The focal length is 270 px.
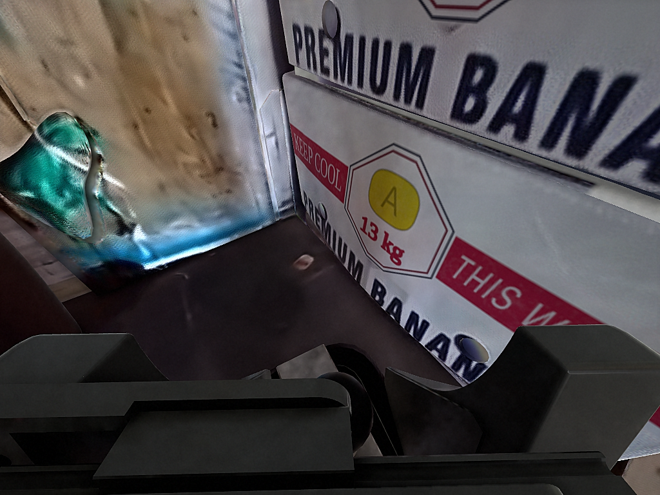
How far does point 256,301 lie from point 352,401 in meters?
0.30

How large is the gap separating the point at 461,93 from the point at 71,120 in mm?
377

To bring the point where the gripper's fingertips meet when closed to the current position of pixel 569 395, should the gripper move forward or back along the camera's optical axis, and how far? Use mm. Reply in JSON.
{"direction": "back", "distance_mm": 107}

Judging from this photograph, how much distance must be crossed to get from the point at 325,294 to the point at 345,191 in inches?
6.22

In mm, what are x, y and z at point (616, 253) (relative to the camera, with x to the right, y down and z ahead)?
(160, 3, 150)

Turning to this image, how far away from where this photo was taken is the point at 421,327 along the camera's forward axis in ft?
1.00

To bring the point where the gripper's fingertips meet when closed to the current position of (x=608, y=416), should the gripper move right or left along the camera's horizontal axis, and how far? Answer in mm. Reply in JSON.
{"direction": "right", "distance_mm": 49}

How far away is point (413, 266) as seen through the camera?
280 mm

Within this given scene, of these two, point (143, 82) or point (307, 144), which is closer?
point (143, 82)

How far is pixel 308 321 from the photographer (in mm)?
372

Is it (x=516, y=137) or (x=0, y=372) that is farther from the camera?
(x=516, y=137)

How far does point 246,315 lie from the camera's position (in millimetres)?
383

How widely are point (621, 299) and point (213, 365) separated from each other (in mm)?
376

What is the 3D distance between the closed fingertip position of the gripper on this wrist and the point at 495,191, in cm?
16.8

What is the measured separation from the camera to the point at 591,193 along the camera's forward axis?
0.15 metres

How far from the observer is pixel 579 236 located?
0.528 ft

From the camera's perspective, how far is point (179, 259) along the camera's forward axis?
0.47 m

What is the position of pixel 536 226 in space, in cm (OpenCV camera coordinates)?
(13.6, -1.4, 17.7)

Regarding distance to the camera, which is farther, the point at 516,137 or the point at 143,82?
the point at 143,82

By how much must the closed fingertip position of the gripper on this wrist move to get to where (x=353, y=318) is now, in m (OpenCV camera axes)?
(0.034, 0.027, 0.222)

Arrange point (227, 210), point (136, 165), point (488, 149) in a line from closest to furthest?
1. point (488, 149)
2. point (136, 165)
3. point (227, 210)

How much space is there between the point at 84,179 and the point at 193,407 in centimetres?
40.3

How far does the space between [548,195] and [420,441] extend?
161 millimetres

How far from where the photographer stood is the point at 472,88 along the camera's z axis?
173 mm

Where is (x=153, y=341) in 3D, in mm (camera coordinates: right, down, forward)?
(-236, 125, 359)

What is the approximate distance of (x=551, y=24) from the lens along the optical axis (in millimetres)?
132

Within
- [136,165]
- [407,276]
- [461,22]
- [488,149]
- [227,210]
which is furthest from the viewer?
[227,210]
